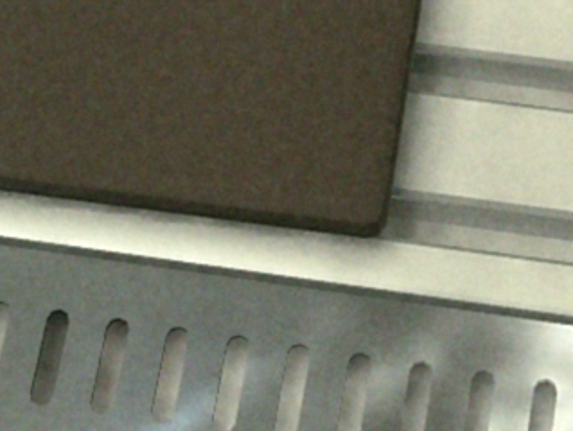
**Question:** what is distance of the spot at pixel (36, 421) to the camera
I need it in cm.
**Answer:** The camera depth at the spot at pixel (36, 421) is 43.0 cm.

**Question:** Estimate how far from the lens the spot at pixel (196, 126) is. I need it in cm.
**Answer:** From the lens, the spot at pixel (196, 126) is about 44.0 cm away.

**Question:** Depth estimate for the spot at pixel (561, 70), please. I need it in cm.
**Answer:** The camera's distance to the spot at pixel (561, 70) comes out to 45.2 cm.

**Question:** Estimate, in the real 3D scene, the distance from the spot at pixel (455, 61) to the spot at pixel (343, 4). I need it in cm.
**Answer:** The distance from the spot at pixel (455, 61) to the spot at pixel (343, 4) is 2.7 cm.

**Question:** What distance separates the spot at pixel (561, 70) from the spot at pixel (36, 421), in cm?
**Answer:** Measured point to point, the spot at pixel (561, 70) and the spot at pixel (36, 421) are 11.7 cm apart.

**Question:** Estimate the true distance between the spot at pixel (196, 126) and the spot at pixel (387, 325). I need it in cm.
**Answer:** A string stretched from the spot at pixel (196, 126) to the spot at pixel (387, 325) would measure 5.0 cm.

